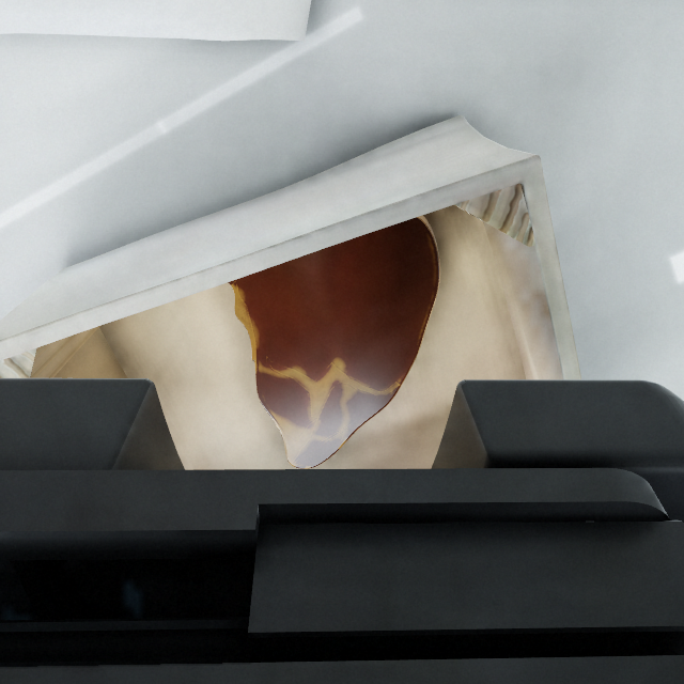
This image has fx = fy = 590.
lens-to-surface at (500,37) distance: 0.165 m
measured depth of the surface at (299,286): 0.178 m
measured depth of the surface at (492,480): 0.041 m
